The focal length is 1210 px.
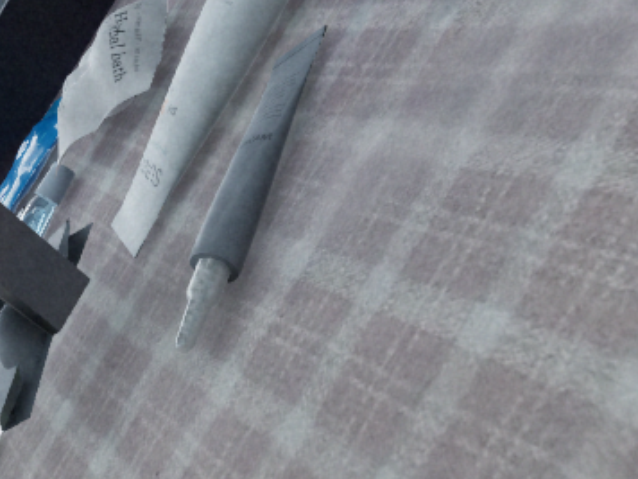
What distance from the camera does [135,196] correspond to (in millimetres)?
458

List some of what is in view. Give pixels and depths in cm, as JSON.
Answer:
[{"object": "grey cream tube", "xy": [250, 185], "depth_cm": 36.7}, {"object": "white packet", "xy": [137, 42], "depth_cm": 52.4}, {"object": "white sunscreen tube", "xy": [221, 42], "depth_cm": 43.1}]

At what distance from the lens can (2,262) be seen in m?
0.379

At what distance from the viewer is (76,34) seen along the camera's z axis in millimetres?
657

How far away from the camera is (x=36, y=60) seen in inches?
25.67

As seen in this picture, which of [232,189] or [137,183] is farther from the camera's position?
[137,183]

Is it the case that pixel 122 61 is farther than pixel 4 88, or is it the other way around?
pixel 4 88

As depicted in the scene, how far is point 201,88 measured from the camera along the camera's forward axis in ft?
1.421

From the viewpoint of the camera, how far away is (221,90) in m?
0.432

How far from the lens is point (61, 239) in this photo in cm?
40.8

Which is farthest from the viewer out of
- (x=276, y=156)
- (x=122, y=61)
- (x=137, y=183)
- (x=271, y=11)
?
(x=122, y=61)

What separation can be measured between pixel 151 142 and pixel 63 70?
224mm

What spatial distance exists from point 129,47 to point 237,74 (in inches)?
4.17

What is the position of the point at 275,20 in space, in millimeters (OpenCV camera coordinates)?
(-16, -79, 437)

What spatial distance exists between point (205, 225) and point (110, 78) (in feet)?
0.574

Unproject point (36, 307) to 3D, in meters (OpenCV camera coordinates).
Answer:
(-0.089, 0.022, 0.383)

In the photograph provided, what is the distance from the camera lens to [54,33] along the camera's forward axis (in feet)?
2.141

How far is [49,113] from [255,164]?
0.301 meters
